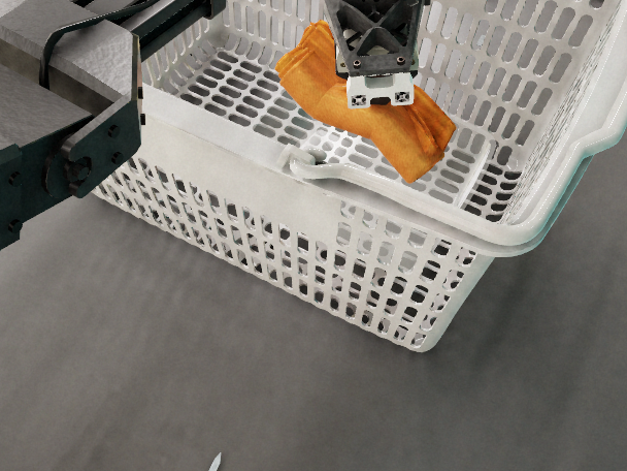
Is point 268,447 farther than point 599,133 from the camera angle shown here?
Yes

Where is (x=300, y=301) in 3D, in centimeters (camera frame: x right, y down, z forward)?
(-1.2, 5.9, 72.4)

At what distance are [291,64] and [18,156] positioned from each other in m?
0.416

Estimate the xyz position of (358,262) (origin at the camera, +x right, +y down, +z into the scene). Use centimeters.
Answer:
(4.1, 2.5, 73.6)

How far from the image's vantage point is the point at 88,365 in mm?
683

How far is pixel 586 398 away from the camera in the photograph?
2.237 feet

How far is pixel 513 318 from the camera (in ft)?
2.367

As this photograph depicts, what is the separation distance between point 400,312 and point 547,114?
0.865 feet

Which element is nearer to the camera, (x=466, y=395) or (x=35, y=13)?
(x=35, y=13)

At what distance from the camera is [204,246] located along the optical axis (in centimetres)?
71.8

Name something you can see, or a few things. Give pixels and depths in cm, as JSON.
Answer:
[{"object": "grey shopping basket", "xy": [607, 104], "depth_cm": 53.0}]

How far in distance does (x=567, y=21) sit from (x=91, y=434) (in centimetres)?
69.6

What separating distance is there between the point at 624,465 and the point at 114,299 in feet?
1.474

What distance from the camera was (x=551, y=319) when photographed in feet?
2.370

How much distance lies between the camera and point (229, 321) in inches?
27.95

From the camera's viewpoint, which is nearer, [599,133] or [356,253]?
[599,133]

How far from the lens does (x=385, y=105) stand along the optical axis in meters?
0.646

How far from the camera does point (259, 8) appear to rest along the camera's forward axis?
0.843 meters
